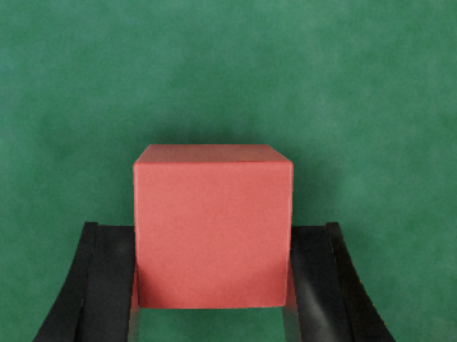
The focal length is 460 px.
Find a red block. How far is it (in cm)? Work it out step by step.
Position in the image: (222, 226)
Endpoints: (135, 226), (291, 226)
Apparent size = 291 - 135 = 156 px
Physical size ≈ 3.5 cm
Depth = focal length · physical size / apparent size = 460 · 3.5 / 156 = 10.3 cm
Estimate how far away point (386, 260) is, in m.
0.137
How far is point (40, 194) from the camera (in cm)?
13.6
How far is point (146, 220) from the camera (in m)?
0.099
